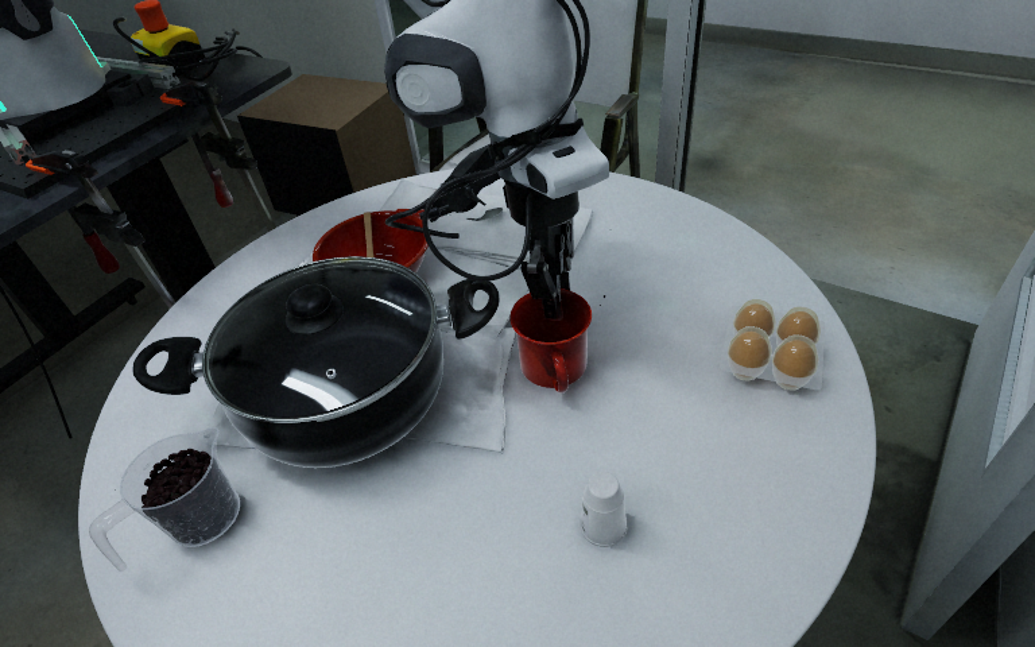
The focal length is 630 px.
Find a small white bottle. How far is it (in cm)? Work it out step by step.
Pixel: (609, 512)
Edges: (582, 509), (624, 509)
Apparent size = 624 - 582 = 42 px
Physical size ≈ 3.8 cm
Depth = focal length × physical size / apparent size = 630 × 3.8 / 42 = 57.0 cm
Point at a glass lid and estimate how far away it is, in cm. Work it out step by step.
Pixel: (270, 364)
Edges: (205, 379), (435, 302)
Apparent size = √((435 - 205)² + (379 - 302)²) = 243 px
Physical size ≈ 24.0 cm
Depth = focal length × physical size / apparent size = 630 × 24.0 / 243 = 62.2 cm
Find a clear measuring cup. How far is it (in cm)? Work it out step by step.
Pixel: (198, 519)
Edges: (143, 450), (172, 540)
Apparent size = √((172 - 143)² + (540 - 450)²) = 95 px
Physical size ≈ 9.0 cm
Depth = focal length × physical size / apparent size = 630 × 9.0 / 95 = 59.7 cm
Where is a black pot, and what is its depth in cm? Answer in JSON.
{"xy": [399, 403], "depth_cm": 62.9}
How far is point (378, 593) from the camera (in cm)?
56.8
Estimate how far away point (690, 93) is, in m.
1.743
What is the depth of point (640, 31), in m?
1.617
